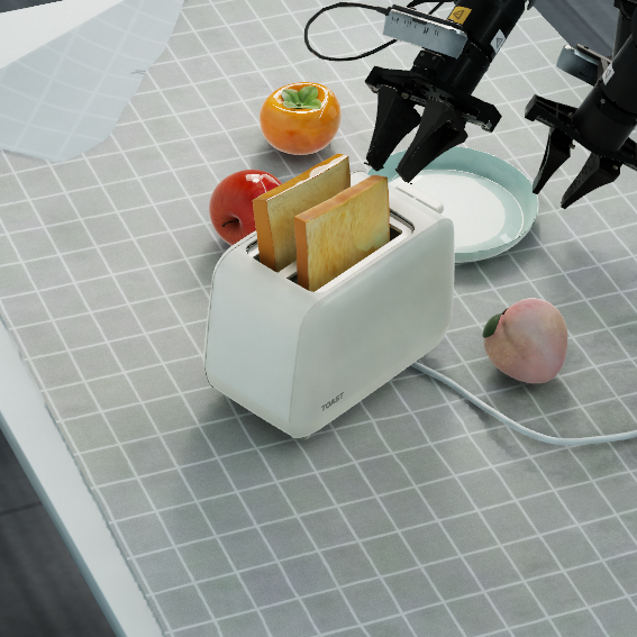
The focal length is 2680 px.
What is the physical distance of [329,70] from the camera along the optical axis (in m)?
2.946

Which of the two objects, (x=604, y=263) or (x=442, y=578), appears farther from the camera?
(x=604, y=263)

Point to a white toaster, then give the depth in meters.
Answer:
(254,312), 2.397 meters

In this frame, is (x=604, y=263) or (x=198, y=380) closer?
(x=198, y=380)

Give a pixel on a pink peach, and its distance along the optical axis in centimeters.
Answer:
(538, 340), 250.7 centimeters

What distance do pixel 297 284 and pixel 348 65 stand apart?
62.7 centimetres

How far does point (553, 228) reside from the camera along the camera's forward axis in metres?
2.745

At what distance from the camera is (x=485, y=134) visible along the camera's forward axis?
2.867 m

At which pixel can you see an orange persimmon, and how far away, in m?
(306,117), 2.779 m

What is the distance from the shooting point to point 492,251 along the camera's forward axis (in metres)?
2.679

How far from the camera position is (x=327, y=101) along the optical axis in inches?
110.15

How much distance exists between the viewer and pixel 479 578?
2343 millimetres

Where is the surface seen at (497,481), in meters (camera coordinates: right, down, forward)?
(0.162, 0.148, 2.442)

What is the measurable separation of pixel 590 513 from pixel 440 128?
37.6 cm

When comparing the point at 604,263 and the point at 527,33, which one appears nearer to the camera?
the point at 604,263

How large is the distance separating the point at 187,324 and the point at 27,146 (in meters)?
0.332

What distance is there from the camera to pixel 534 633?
2.296 m

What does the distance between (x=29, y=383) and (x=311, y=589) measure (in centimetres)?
37.2

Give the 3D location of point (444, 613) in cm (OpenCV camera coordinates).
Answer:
(10.8, 25.4, 230.7)

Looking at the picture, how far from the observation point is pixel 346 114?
2.882 m
